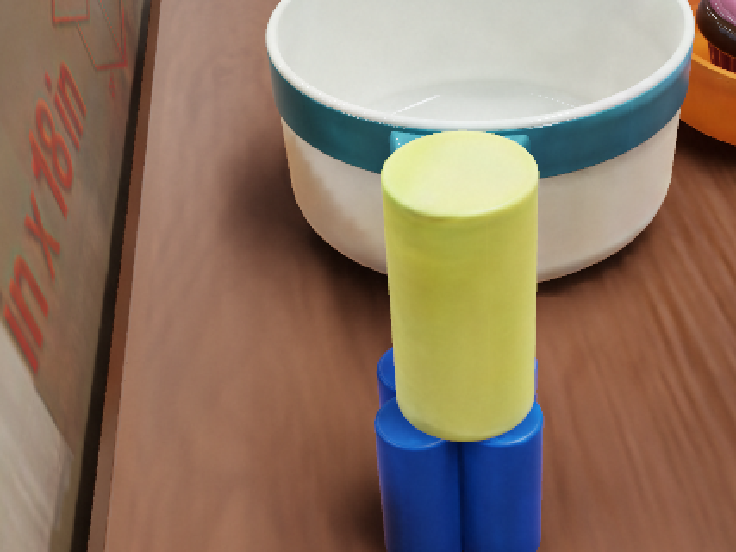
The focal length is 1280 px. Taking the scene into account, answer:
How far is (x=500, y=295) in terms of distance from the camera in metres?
0.245

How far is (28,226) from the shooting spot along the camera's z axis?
40.1 cm

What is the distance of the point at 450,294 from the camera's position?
24.3 centimetres

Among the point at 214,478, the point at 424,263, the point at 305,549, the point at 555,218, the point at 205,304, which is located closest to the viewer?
the point at 424,263

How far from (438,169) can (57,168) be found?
23.6 centimetres

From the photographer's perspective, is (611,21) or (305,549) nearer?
(305,549)

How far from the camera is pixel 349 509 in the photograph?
12.14 inches

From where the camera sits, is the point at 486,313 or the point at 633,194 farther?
the point at 633,194

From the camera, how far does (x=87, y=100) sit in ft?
1.655

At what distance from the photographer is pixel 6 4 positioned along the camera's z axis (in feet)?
1.421

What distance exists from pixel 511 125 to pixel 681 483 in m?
0.099

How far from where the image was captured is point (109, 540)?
305 mm

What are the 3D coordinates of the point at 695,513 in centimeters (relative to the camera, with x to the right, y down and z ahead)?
(7.7, 5.6, 30.1)

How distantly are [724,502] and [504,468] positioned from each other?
6.6cm

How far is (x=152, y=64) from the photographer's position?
503 mm

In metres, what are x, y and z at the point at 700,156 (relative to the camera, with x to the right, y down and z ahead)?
(0.110, -0.039, 0.423)

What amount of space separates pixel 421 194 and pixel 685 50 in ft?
0.482
